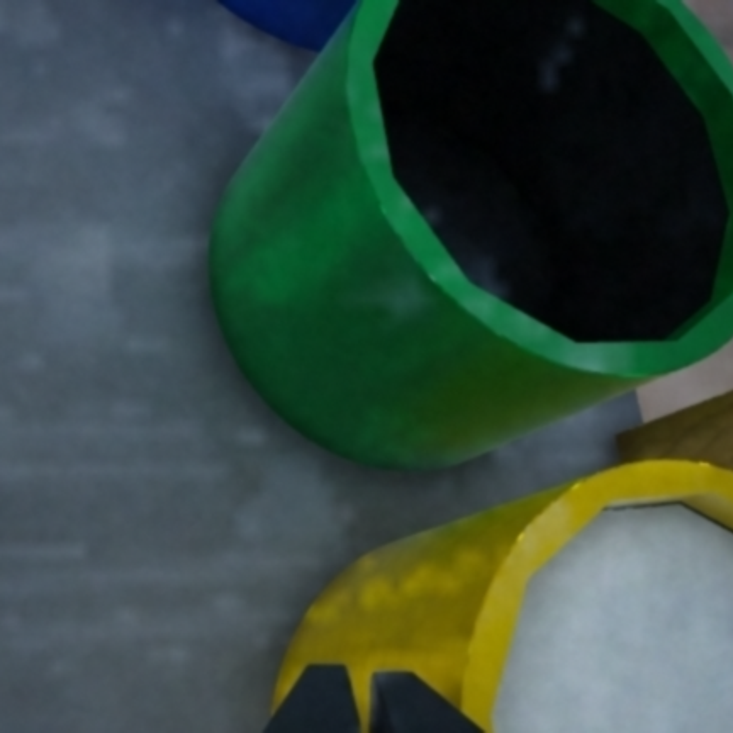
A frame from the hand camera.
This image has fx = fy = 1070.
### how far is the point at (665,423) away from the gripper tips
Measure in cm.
16.5 cm from the fingertips.

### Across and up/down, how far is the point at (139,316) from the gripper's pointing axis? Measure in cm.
You'd move 3.5 cm left and 1.6 cm up.

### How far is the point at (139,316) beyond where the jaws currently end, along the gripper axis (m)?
It's 0.129 m.

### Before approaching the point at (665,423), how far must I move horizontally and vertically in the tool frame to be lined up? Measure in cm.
Shift 8.5 cm right and 1.2 cm down.

